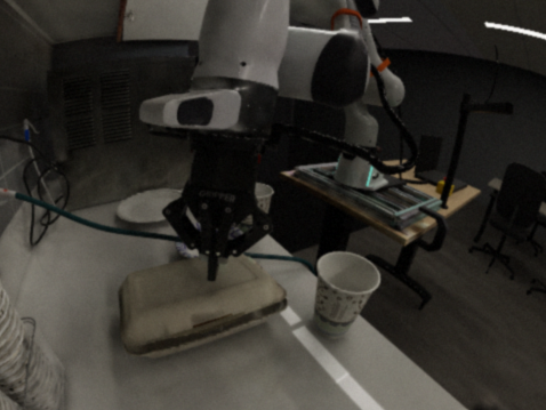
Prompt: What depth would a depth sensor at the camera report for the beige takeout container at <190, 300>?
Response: 28.3 centimetres

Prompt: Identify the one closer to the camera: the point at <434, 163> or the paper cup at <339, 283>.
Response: The paper cup at <339, 283>

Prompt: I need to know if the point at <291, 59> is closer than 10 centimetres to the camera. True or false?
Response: False

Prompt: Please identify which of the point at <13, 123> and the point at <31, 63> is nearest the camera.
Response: The point at <13, 123>

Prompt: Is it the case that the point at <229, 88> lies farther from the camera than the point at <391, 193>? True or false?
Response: False

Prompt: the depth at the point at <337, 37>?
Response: 24.0 centimetres

